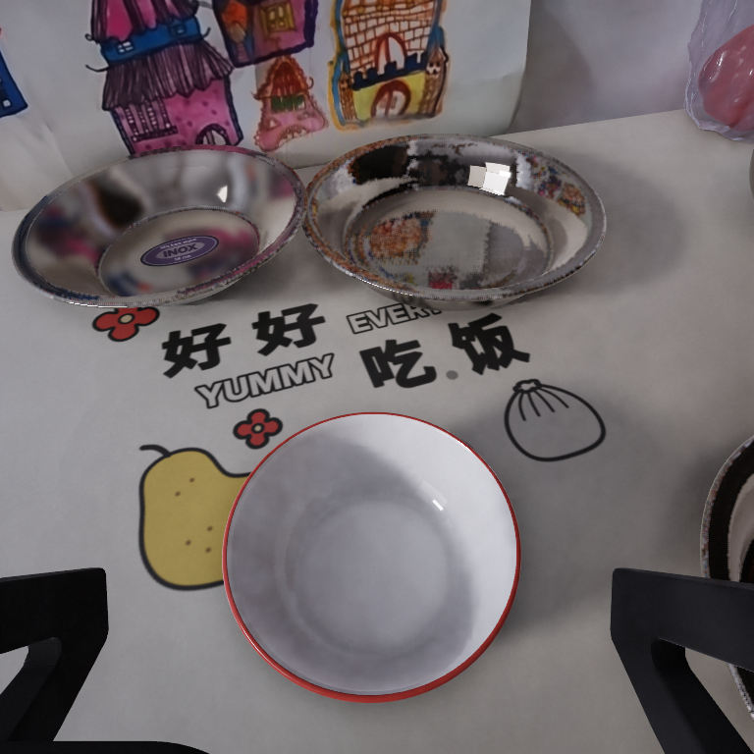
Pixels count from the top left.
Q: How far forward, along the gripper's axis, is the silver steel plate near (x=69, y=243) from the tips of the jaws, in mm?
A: 187 mm in the pointing direction.
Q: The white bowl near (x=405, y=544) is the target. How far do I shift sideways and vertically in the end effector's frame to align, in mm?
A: It's 13 mm to the right and 20 mm down.
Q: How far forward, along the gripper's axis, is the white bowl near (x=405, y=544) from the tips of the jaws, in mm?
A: 74 mm in the pointing direction.
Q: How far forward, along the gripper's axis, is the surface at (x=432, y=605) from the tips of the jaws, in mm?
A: 59 mm in the pointing direction.
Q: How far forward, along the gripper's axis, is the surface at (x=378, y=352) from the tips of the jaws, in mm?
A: 145 mm in the pointing direction.
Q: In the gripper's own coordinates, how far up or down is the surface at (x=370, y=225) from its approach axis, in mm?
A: The up/down move of the end effector in its own frame that lines it up with the surface at (x=370, y=225) is 116 mm up.
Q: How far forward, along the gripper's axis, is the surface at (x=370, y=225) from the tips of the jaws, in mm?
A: 217 mm in the pointing direction.
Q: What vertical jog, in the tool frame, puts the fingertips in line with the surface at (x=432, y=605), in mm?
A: The up/down move of the end effector in its own frame that lines it up with the surface at (x=432, y=605) is 34 mm down.
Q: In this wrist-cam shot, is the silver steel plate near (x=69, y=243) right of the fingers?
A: No
